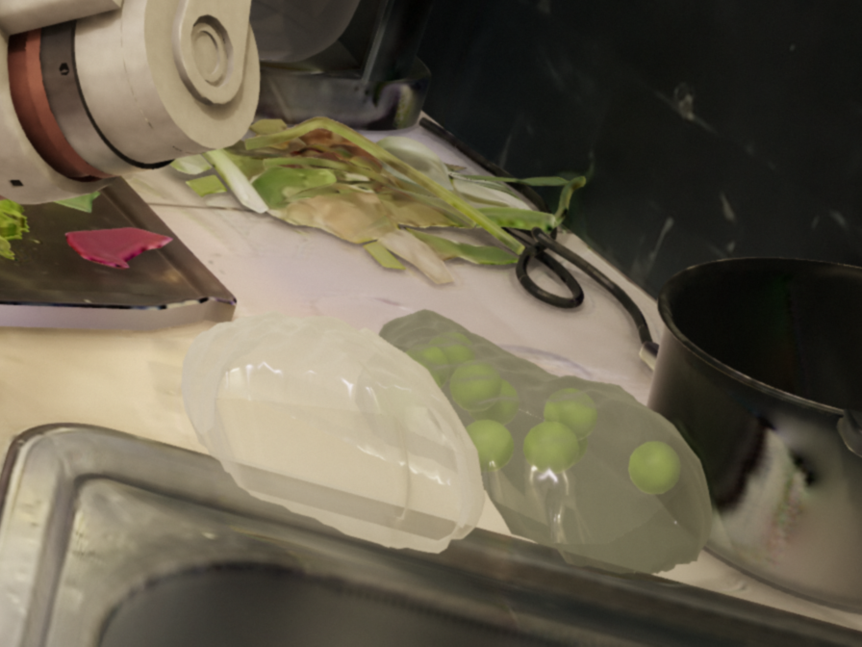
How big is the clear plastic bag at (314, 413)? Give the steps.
Physical span ~ 14.8 cm
Endpoints: (183, 360), (482, 482)
Span in pixels = sqrt((482 - 183)**2 + (482 - 360)**2) = 323 px
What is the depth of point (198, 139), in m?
0.786
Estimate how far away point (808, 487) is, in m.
1.085
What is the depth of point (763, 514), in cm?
109.9
